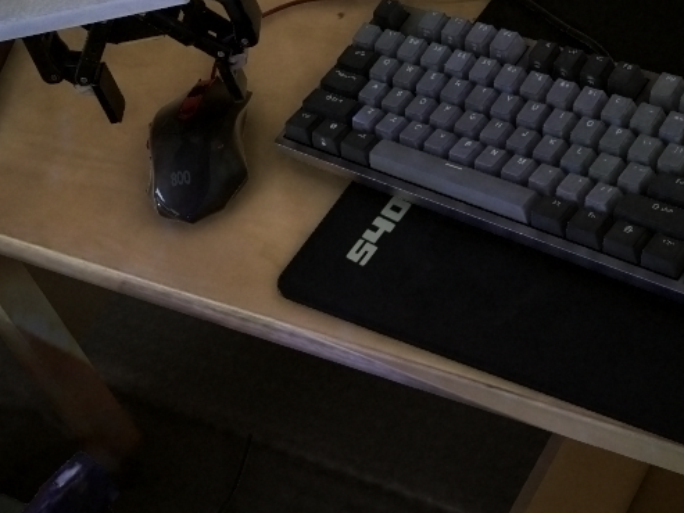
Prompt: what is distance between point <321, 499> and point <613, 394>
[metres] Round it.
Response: Approximately 0.99 m.

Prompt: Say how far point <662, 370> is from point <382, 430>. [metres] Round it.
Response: Approximately 1.00 m.

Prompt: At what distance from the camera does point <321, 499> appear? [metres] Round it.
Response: Approximately 1.74 m.

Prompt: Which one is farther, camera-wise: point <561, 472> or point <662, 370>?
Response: Point <561, 472>.

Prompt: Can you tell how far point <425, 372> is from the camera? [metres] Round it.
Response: Approximately 0.84 m.

